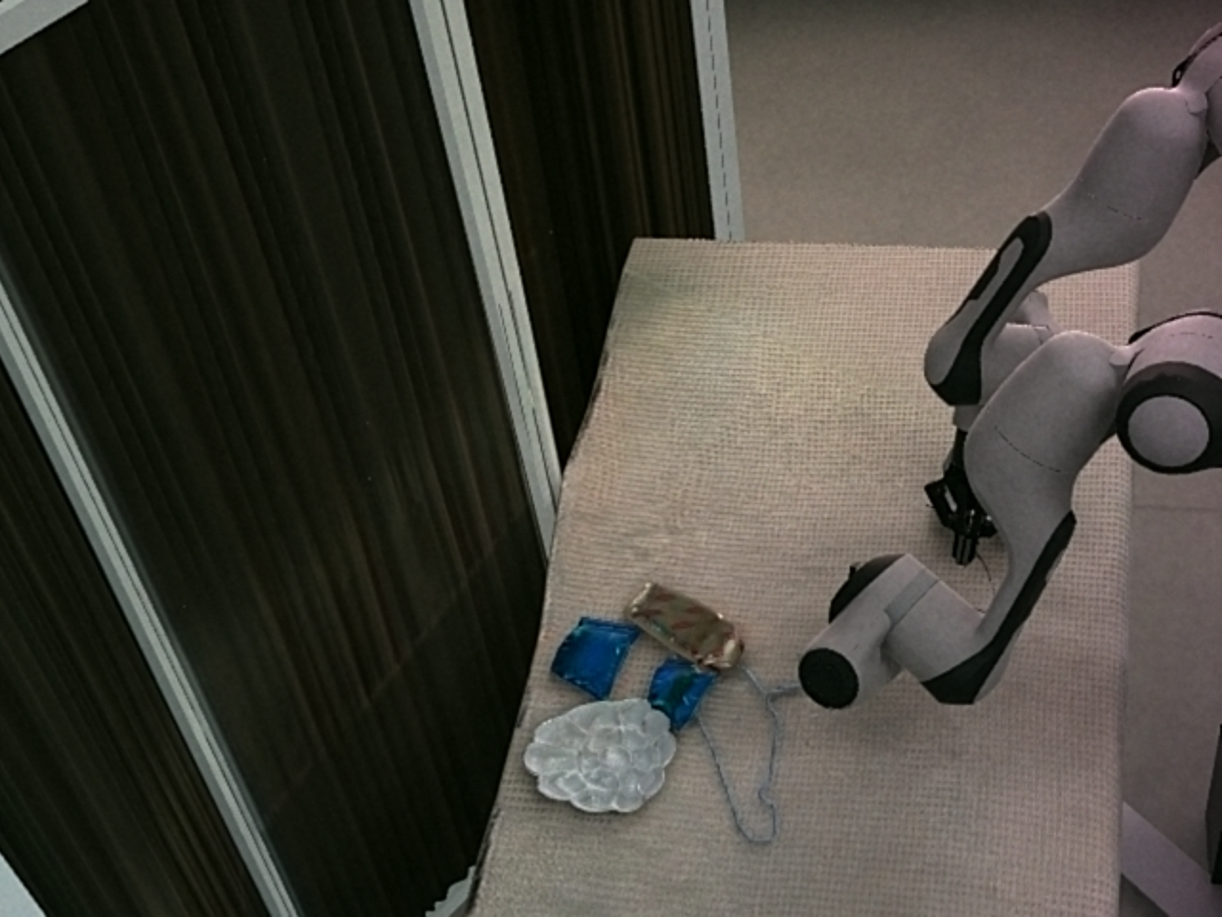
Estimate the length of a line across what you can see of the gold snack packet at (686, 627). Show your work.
True size ≈ 7.2 cm
Edges: (670, 648), (704, 605)
Size in the image = √((704 - 670)² + (648 - 605)²) = 55 px
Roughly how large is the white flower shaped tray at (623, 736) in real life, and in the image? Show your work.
True size ≈ 18.4 cm
Edges: (521, 754), (674, 754)
Size in the image = 674 - 521 = 153 px
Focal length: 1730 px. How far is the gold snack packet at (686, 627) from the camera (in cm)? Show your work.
Distance from the camera = focal length × true size / size in the image = 1730 × 7.2 / 55 = 226.5 cm
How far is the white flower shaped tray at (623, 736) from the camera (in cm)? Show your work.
Distance from the camera = focal length × true size / size in the image = 1730 × 18.4 / 153 = 208.1 cm
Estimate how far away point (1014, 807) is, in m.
1.945
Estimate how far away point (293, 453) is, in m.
2.040
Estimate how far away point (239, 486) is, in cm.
199.5
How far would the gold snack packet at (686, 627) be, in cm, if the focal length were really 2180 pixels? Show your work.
Distance from the camera = focal length × true size / size in the image = 2180 × 7.2 / 55 = 285.4 cm
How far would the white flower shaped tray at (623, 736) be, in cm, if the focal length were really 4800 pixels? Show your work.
Distance from the camera = focal length × true size / size in the image = 4800 × 18.4 / 153 = 577.3 cm
